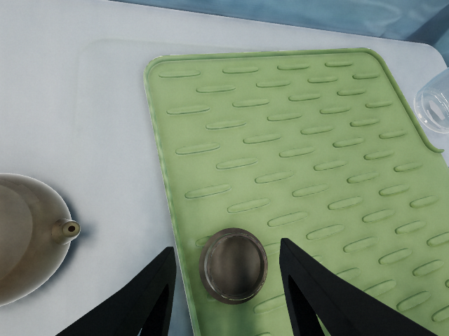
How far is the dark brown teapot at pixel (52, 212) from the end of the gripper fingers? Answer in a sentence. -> From the end effector fingertips to the dark brown teapot at pixel (52, 212) it is 11.6cm.
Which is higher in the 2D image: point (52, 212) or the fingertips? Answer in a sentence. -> Point (52, 212) is higher in the 2D image.
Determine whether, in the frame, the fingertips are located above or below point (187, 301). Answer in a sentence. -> The fingertips appear above point (187, 301) in the frame.
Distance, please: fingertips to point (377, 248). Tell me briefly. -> Straight-line range from the fingertips to point (377, 248): 19.6cm.
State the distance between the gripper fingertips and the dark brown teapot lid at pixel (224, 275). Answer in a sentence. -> From the end effector fingertips to the dark brown teapot lid at pixel (224, 275) it is 8.2cm.
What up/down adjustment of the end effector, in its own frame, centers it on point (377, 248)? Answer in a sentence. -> The gripper's vertical error to point (377, 248), expressed in its own frame, is 8.7cm down.
